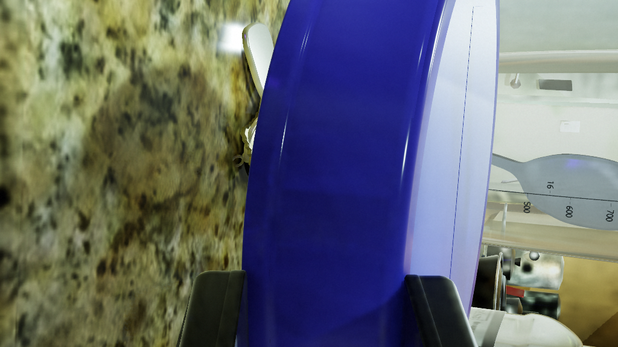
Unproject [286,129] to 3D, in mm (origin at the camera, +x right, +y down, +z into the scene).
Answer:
(-3, -6, 102)

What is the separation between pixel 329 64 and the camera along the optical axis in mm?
103

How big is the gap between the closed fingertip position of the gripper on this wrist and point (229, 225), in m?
0.198

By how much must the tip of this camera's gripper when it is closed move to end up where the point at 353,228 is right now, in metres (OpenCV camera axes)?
(0.004, -0.016, -0.009)

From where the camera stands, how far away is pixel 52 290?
0.196 m

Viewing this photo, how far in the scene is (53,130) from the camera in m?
0.192

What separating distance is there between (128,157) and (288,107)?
0.445 ft

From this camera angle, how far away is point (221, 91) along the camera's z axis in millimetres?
286

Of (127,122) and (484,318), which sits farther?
(484,318)

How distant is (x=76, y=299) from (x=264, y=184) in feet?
0.413

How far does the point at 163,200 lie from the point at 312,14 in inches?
6.07

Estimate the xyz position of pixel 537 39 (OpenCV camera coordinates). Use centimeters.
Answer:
(14.2, -8.3, 44.7)

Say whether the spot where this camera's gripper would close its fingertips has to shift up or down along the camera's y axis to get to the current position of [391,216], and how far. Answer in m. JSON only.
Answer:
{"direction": "up", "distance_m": 0.017}

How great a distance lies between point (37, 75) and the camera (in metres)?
0.184

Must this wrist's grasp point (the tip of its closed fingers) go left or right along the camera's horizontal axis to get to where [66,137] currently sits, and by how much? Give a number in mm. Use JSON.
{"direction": "left", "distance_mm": 69}

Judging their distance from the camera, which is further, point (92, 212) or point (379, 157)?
point (92, 212)

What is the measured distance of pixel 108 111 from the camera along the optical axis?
21.5 centimetres

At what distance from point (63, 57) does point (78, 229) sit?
0.049m

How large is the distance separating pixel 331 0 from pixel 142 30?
0.442 feet

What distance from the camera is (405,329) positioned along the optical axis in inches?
3.86

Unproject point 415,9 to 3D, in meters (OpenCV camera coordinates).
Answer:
(0.015, -0.024, 0.104)

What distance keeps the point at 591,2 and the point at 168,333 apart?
309mm

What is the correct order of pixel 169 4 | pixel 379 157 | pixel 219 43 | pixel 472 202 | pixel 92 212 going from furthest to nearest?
pixel 219 43, pixel 169 4, pixel 92 212, pixel 472 202, pixel 379 157

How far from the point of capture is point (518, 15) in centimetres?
43.6

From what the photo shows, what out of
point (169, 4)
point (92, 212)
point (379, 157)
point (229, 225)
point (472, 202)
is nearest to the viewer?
point (379, 157)

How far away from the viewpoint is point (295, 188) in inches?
3.99

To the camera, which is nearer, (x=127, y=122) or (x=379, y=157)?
(x=379, y=157)
